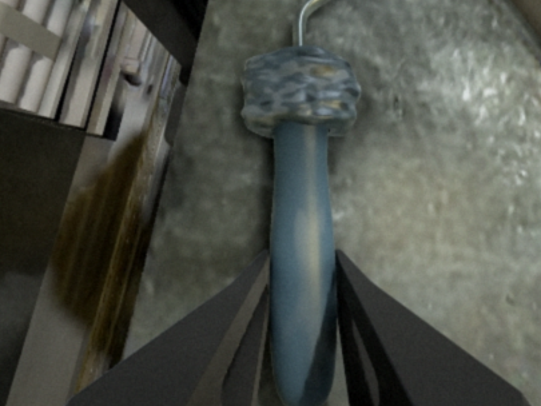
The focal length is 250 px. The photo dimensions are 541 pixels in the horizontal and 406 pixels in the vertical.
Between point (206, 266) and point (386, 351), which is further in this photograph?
point (206, 266)

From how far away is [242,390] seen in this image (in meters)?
0.087

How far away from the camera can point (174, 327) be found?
0.062 meters

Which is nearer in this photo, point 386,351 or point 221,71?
point 386,351

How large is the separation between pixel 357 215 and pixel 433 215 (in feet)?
0.125

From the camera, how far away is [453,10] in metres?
0.109

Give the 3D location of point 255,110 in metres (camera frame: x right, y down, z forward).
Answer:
(-0.004, -0.038, 0.097)

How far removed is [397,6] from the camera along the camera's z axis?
0.113 meters

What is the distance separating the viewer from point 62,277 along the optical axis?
805mm

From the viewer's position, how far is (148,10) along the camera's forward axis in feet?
1.436

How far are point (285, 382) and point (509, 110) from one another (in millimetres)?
163

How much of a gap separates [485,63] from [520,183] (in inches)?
2.56

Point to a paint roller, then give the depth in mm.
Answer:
(301, 290), 95 mm

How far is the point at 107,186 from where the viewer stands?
784 mm

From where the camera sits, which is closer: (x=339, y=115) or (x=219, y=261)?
(x=339, y=115)

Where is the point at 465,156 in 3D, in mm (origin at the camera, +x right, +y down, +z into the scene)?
(100, -24, 109)

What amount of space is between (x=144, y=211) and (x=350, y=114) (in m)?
0.983

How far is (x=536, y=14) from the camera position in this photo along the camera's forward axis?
0.098 meters
